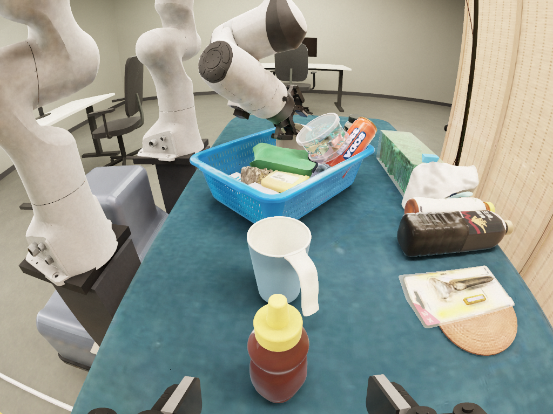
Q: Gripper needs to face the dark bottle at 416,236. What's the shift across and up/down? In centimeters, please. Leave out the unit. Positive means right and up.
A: [22.4, 8.2]
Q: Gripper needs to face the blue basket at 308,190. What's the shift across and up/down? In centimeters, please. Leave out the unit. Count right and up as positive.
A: [5.2, 16.8]
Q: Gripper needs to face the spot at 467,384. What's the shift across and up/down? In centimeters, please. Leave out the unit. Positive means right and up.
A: [23.7, -11.4]
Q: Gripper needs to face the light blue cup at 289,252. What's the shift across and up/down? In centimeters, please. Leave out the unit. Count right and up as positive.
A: [1.4, 6.3]
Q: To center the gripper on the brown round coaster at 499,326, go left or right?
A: right
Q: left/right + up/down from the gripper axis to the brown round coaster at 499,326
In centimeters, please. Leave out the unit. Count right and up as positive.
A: [33.3, -6.4]
